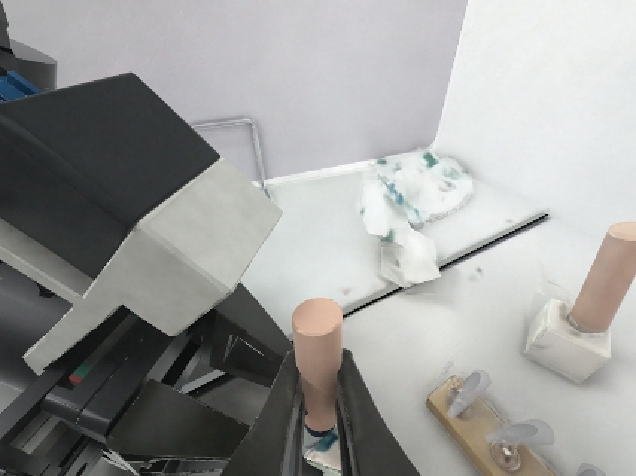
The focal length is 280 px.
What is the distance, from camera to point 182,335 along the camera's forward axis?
11.1cm

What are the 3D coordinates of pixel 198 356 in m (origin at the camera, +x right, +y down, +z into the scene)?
(-0.065, 0.065, 0.155)

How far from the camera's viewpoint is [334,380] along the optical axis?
85 millimetres

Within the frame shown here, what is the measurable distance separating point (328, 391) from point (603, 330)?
15.2cm

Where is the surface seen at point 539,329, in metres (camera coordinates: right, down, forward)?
(0.127, 0.052, 0.161)

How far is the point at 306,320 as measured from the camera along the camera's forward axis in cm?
7.3

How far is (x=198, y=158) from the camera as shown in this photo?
6.1 cm

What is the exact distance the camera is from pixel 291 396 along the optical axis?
0.239 feet

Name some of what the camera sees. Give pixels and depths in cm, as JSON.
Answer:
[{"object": "large crumpled stained tissue", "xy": [417, 201], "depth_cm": 28.0}, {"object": "wooden strip", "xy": [505, 448], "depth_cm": 12.2}, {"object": "white polish bottle", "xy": [560, 336], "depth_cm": 14.8}, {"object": "peach handled nail polish brush", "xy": [322, 317], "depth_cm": 7.3}]

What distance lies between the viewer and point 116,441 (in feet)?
0.267

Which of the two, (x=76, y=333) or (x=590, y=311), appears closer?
(x=76, y=333)

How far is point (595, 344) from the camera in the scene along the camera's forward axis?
143 mm

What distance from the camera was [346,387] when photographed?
0.248 ft

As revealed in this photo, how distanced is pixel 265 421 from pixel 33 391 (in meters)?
0.073

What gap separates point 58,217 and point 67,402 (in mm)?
66

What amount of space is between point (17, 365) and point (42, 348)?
38 millimetres

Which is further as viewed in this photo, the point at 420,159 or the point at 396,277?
the point at 420,159

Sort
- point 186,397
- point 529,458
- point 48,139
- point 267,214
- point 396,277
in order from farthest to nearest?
point 396,277 → point 529,458 → point 186,397 → point 267,214 → point 48,139
